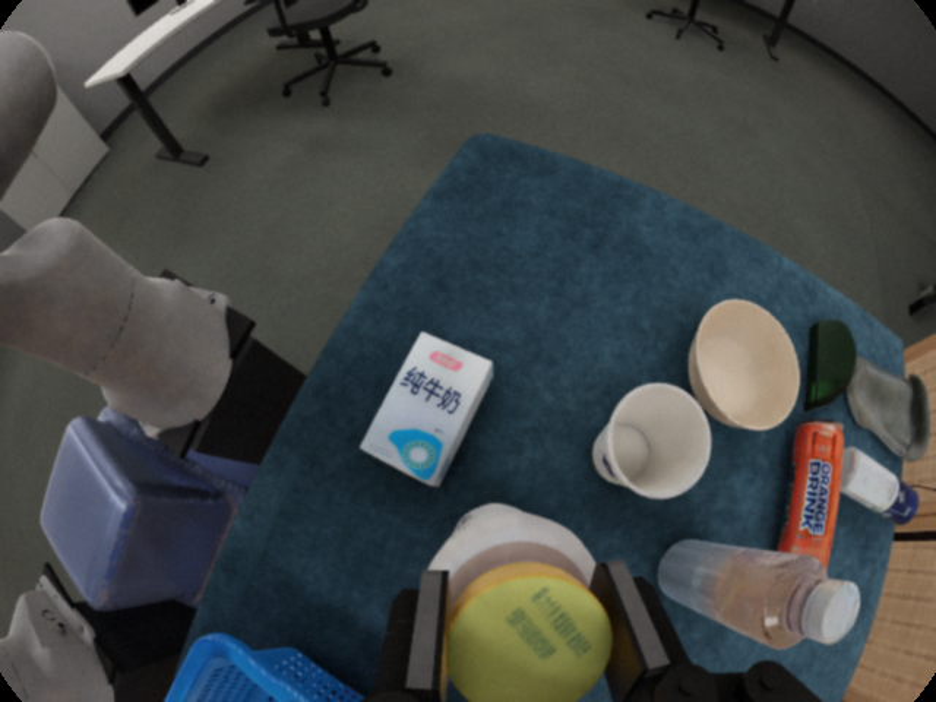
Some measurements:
The forward offset of the paper cup near (661, 438) from the gripper's fingertips along the approach axis is 19.1 cm.
You point straight at the clear bottle near (752, 600) after moving 13.9 cm to the right and 8.0 cm down.
To reach the paper cup near (661, 438), the hand has to go right.
In the pointing direction, the distance still to close between the jaws and the clear bottle near (752, 600) is 3.4 cm.
In the gripper's forward direction, the gap from the tips to the milk carton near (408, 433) measures 19.3 cm.
